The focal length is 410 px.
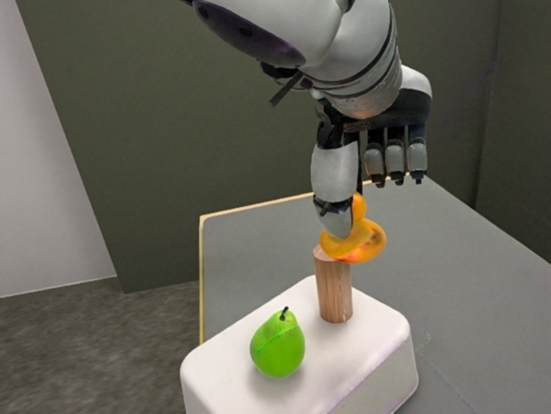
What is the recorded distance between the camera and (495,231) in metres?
0.837

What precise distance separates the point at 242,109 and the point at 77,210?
0.971 metres

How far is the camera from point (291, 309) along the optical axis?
1.877ft

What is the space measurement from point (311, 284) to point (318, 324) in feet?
0.281

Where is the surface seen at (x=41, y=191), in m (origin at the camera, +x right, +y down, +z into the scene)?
(-1.122, -0.072, 1.986)

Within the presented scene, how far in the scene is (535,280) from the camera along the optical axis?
69.2cm

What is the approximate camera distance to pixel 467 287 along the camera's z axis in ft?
2.294

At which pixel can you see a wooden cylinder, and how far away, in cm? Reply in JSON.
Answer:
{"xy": [331, 299], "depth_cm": 51.9}

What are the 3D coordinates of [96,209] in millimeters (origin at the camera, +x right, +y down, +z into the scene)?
(-833, 10, 1929)

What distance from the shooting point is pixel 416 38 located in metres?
1.799

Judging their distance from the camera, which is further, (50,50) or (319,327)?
(50,50)

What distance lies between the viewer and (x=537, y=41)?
1564 mm

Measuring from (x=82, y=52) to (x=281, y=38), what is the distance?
1780 millimetres

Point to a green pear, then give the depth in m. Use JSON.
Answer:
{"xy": [268, 348], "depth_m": 0.440}

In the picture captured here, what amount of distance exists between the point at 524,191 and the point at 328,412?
172.0 cm

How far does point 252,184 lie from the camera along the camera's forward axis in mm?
1984

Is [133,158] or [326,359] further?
[133,158]

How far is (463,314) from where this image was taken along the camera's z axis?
2.118 ft
